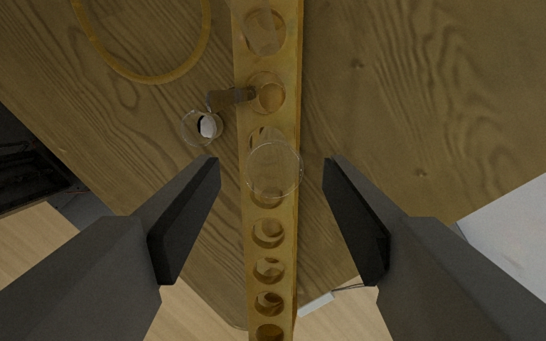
Q: Please report the distance between the lens and the yellow rubber tube at (146, 80).
A: About 268 mm from the camera.
Q: How far does the glass test tube at (276, 155) sit from the surface at (215, 310)?
A: Approximately 349 mm.
Q: Checking: how far is the glass test tube at (276, 155) from my camera right now?
A: 150 mm or so.
Q: Not the pixel distance, the real one: how far is the yellow rubber tube at (146, 80) from the small clear beaker at (197, 139)?
A: It's about 95 mm.
Q: Which one is deeper in the image, the surface at (215, 310) or the small clear beaker at (197, 139)?
A: The surface at (215, 310) is the more distant one.
Q: How far away does the surface at (13, 93) sit from the point where this was shot?
A: That's 286 mm.
Q: Now find how far the surface at (128, 174) is from the surface at (79, 145).
A: Looks like 72 mm.
